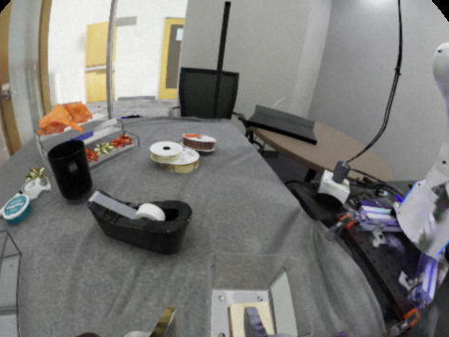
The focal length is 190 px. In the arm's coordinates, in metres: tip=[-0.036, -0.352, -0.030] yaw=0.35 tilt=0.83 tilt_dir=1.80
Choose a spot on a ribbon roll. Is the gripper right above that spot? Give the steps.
Ribbon roll: pixel (173, 153)
Going straight down, the gripper lands at: (206, 333)
Gap right in the image ≈ -0.094 m
Gap up in the image ≈ 0.366 m
Image right, in the arm's axes = (cos(yaw), sin(yaw)) = (cos(0.35), sin(0.35)) = (0.939, 0.343)
Image up, in the arm's axes = (-sin(yaw), cos(yaw)) = (-0.343, 0.939)
Move = gap right * image right + gap up * image up = -0.094 * (0.939, 0.343) + 0.366 * (-0.343, 0.939) = (-0.214, 0.311) m
Target = tip + move = (-0.036, -0.352) + (-0.214, 0.311) = (-0.250, -0.041) m
Length of the move = sqrt((-0.214)^2 + 0.311^2) = 0.378 m
Lined up (within 0.02 m)? 0.378 >= 0.02, so no
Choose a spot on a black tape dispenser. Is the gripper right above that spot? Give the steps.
Black tape dispenser: pixel (162, 236)
Going straight down, the gripper lands at: (206, 333)
Gap right in the image ≈ -0.059 m
Gap up in the image ≈ 0.121 m
Image right, in the arm's axes = (cos(yaw), sin(yaw)) = (cos(0.35), sin(0.35)) = (0.939, 0.343)
Image up, in the arm's axes = (-sin(yaw), cos(yaw)) = (-0.343, 0.939)
Move = gap right * image right + gap up * image up = -0.059 * (0.939, 0.343) + 0.121 * (-0.343, 0.939) = (-0.097, 0.093) m
Target = tip + move = (-0.036, -0.352) + (-0.097, 0.093) = (-0.133, -0.259) m
Length of the move = sqrt((-0.097)^2 + 0.093^2) = 0.134 m
Lined up (within 0.02 m)? 0.134 >= 0.02, so no
